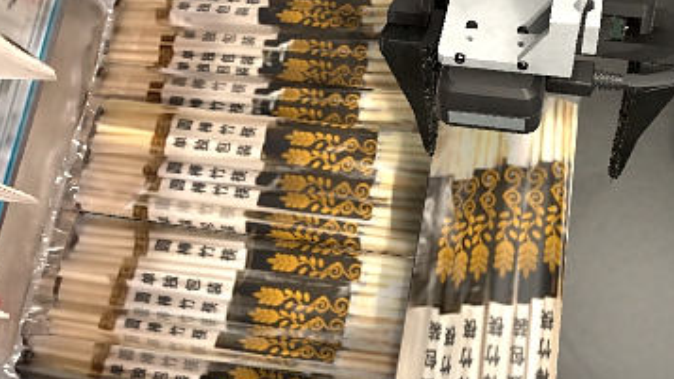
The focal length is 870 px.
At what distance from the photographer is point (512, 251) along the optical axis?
1.386 ft

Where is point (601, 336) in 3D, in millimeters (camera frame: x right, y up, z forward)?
(220, -123, 711)

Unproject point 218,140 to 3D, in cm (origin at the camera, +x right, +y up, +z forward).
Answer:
(-7.2, 3.0, 53.9)

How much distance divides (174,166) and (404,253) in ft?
0.50

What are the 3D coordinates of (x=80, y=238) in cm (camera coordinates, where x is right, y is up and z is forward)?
(-15.5, -2.9, 54.6)

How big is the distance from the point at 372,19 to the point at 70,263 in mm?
240

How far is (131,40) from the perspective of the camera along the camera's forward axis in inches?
23.45

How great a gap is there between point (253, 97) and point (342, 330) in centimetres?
16.8

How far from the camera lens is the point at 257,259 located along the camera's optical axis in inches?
20.30

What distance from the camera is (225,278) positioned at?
1.687ft

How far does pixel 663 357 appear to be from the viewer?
696 millimetres

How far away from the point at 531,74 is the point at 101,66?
0.36 meters

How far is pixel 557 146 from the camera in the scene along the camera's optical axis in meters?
0.43

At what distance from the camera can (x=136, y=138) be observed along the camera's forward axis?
55.0 cm

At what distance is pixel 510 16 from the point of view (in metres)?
0.34

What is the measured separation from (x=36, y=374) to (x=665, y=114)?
542 millimetres

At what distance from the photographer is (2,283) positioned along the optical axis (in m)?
0.51
